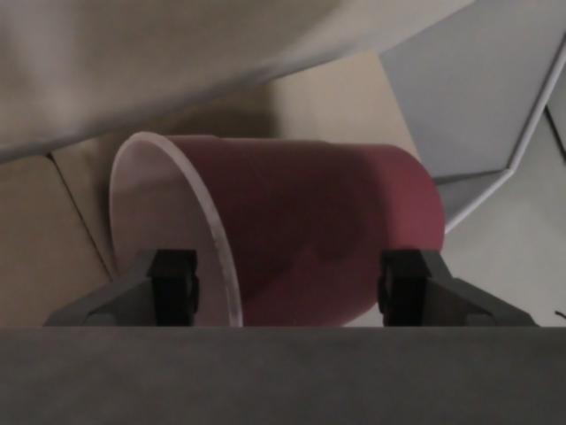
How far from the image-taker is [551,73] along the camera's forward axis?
0.289 metres

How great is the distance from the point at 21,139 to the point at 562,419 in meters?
0.181

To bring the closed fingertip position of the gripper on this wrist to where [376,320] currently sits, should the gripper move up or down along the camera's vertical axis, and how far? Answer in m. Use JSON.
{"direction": "down", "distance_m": 0.078}

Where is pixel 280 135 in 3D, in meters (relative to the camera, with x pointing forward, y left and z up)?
(0.242, 0.001, 0.033)

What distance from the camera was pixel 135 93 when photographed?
0.631 ft

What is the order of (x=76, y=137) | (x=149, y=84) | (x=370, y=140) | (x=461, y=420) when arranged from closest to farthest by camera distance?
(x=461, y=420) → (x=149, y=84) → (x=76, y=137) → (x=370, y=140)

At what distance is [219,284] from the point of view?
21.8cm

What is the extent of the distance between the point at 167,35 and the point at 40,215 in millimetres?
82

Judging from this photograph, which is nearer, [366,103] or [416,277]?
[416,277]

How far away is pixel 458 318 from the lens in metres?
0.126

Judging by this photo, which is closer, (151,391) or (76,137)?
(151,391)

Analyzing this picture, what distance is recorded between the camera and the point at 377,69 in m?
0.266

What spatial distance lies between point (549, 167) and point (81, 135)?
27.1 centimetres

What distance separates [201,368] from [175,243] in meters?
0.130

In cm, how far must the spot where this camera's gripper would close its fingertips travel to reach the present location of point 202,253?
7.3

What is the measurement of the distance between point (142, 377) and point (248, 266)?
0.192ft

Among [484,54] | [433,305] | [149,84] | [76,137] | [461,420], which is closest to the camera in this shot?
[461,420]

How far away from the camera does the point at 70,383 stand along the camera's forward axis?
0.086 metres

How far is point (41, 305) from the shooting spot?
183 millimetres

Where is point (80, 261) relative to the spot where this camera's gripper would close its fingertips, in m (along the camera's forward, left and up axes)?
(0.040, 0.072, -0.001)

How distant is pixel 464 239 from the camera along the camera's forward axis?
400 millimetres

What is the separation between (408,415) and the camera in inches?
3.17

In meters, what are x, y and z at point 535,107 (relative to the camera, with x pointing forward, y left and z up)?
(0.299, -0.135, 0.056)

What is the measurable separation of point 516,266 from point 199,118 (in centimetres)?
25.6

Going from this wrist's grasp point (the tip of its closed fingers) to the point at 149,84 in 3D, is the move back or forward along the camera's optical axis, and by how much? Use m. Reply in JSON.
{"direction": "forward", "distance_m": 0.034}

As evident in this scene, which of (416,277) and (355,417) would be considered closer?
(355,417)

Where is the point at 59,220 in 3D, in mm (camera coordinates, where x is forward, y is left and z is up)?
(193, 77, -3)
